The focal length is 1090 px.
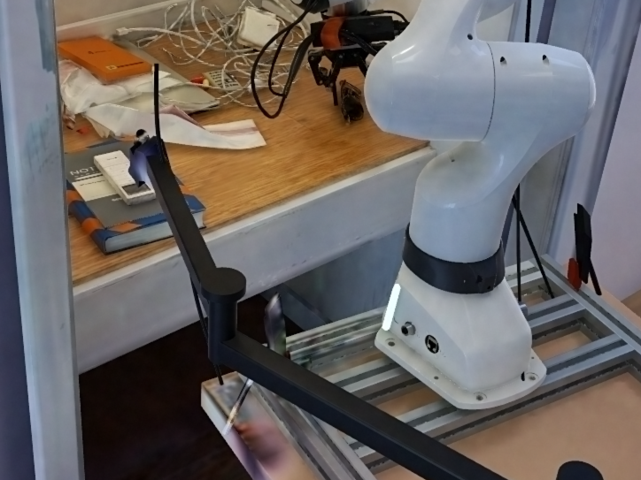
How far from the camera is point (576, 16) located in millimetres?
1677

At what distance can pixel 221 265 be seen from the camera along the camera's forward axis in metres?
1.63

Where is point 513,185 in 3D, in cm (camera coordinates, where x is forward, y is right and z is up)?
(121.9, 21.8, 6.2)

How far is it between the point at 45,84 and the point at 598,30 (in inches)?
35.98

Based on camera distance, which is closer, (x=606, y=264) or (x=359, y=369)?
(x=359, y=369)

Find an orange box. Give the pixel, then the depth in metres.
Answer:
[102,64], 1.915 metres

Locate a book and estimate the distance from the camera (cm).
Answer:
(126, 236), 153.1 cm

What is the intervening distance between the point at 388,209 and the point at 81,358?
0.59m

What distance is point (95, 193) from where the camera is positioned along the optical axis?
158.9cm

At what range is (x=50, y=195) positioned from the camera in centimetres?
120.3

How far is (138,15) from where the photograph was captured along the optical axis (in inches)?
82.14

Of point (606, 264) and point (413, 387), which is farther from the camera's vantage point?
point (606, 264)

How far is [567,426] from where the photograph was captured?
1328 mm

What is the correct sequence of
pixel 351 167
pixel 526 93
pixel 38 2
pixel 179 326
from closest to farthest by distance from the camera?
1. pixel 38 2
2. pixel 526 93
3. pixel 179 326
4. pixel 351 167

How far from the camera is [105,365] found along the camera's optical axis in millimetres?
2432

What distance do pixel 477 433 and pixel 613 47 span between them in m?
0.74

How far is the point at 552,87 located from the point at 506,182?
12.0 centimetres

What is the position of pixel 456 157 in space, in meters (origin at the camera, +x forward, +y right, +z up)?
(1.247, 0.156, 0.095)

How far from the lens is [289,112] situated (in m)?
1.91
